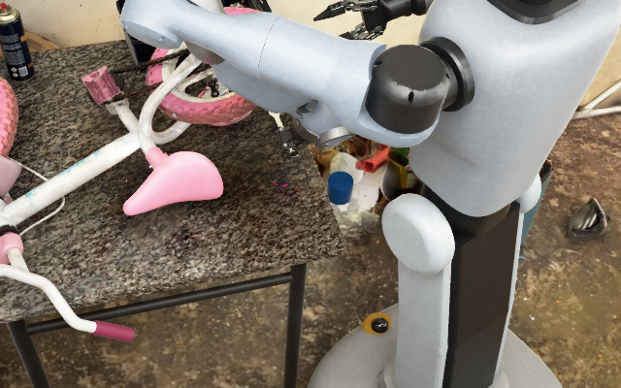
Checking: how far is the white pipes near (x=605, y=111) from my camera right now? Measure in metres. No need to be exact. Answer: 2.9
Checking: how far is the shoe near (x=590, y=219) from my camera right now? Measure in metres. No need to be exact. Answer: 2.5
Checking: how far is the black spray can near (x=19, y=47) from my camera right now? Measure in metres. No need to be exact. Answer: 1.7
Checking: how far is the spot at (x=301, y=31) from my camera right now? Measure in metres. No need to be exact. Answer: 1.1
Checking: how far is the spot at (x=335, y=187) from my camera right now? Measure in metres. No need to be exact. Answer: 2.5
